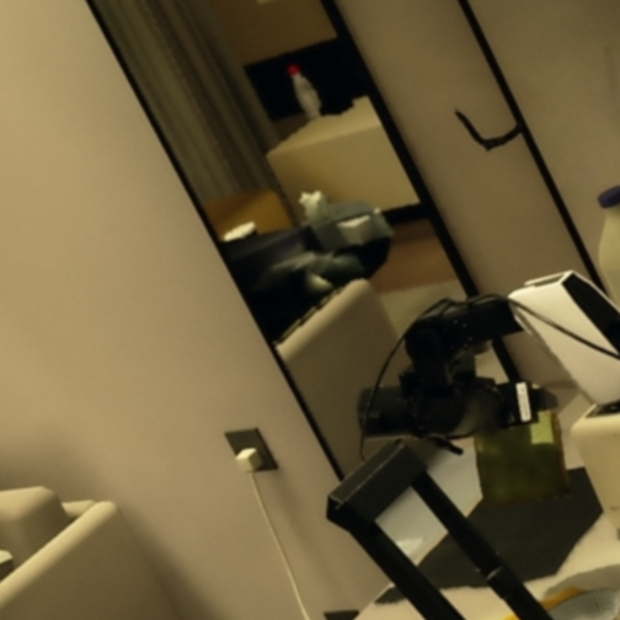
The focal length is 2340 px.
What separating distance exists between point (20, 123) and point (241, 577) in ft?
3.141

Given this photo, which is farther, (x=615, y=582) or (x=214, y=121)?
(x=214, y=121)

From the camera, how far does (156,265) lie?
4.053 metres

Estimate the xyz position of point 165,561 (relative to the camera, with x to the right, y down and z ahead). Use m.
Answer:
(-0.279, 0.486, 4.514)

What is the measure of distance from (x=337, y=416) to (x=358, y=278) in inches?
12.38

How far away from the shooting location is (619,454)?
2.733 m

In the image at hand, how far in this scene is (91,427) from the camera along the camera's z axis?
443.1 cm

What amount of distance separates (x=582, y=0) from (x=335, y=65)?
501 millimetres

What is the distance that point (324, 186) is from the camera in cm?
368.0

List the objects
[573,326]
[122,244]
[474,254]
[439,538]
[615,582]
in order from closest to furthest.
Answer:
[573,326] < [615,582] < [439,538] < [474,254] < [122,244]

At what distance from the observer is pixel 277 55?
11.789 ft

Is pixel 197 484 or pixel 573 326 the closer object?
pixel 573 326

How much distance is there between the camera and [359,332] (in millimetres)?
3809

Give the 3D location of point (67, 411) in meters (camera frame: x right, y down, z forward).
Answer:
(-0.463, 0.193, 4.453)

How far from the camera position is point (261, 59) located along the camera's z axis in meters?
3.619

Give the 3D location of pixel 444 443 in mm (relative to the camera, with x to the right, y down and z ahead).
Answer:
(142, 140, 2458)

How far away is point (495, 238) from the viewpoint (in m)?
3.517

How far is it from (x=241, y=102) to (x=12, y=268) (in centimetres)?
80.3

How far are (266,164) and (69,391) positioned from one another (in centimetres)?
87.0

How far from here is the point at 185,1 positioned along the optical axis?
3.657 metres

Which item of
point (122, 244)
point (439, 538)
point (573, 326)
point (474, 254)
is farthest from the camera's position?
point (122, 244)

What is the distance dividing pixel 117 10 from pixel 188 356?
2.224 feet

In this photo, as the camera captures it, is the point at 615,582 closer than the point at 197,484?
Yes
